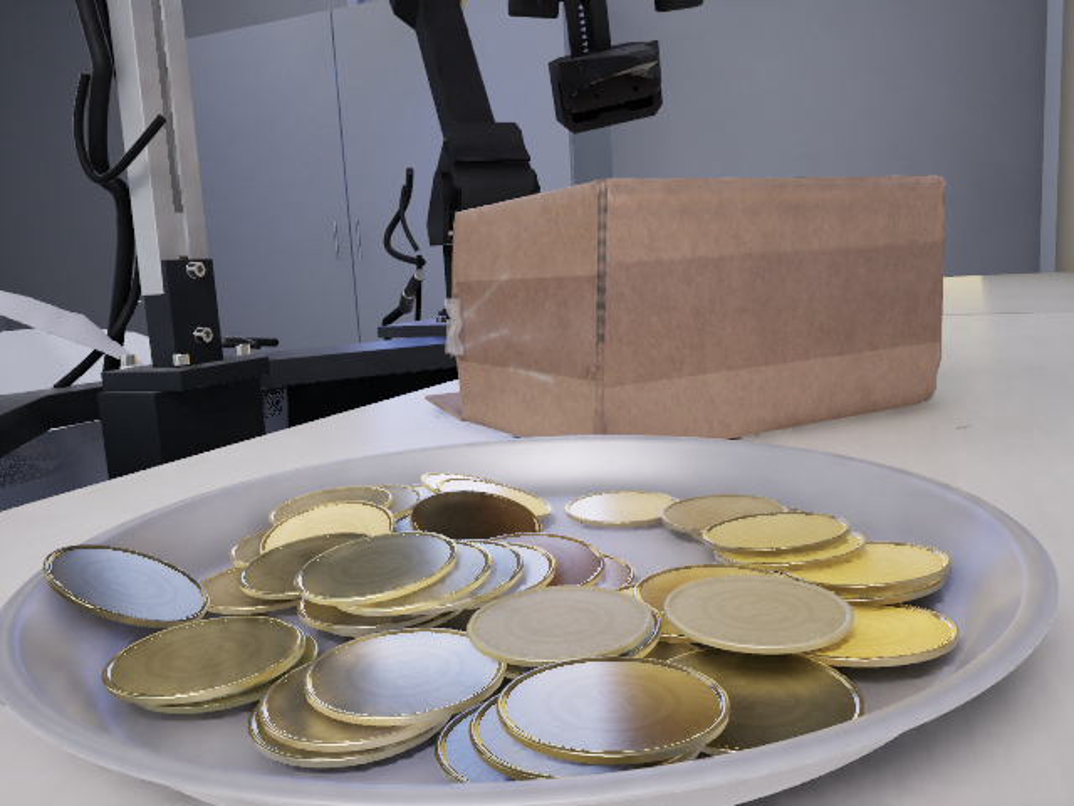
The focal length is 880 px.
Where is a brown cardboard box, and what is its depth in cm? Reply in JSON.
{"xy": [579, 303], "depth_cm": 33.0}
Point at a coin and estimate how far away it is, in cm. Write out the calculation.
Location: (551, 610)
Edge pixels: (468, 636), (651, 611)
Size in the image = sqrt((651 - 468)^2 + (636 - 611)^2) = 185 px
True size: about 3.4 cm
Distance = focal length * true size / size in the image = 880 * 3.4 / 185 = 16.2 cm
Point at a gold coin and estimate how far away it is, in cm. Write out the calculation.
Location: (442, 669)
Edge pixels: (304, 676), (505, 676)
Size in the image = 505 - 304 = 201 px
True size: about 3.4 cm
Distance = focal length * true size / size in the image = 880 * 3.4 / 201 = 14.9 cm
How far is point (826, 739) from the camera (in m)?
0.101
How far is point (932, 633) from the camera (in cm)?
15.2
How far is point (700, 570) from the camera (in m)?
0.190
